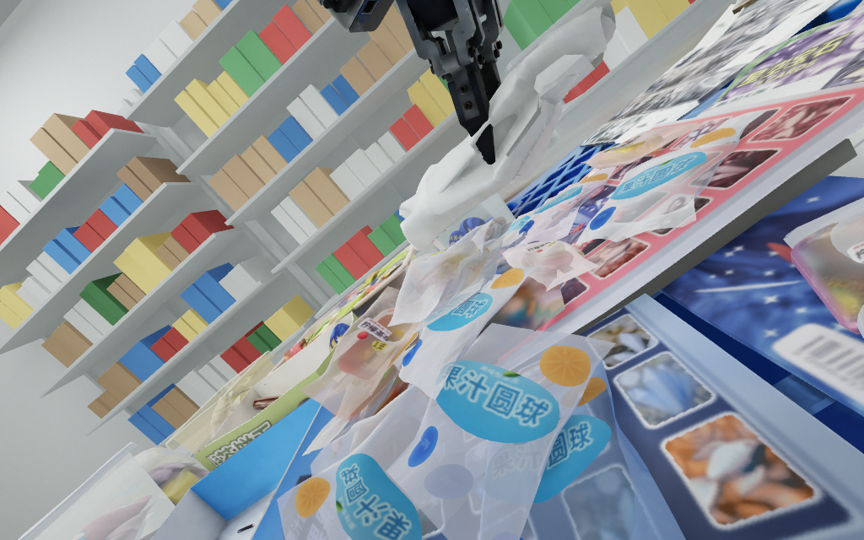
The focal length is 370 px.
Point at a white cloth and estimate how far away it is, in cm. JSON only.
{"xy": [454, 177], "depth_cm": 26.6}
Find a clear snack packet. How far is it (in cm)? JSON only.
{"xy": [690, 167], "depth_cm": 22.2}
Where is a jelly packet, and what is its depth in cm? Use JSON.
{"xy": [546, 251], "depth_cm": 26.1}
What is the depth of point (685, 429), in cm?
13.7
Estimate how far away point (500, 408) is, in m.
0.171
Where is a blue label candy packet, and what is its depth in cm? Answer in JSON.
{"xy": [501, 464], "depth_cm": 15.1}
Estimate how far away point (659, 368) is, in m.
0.166
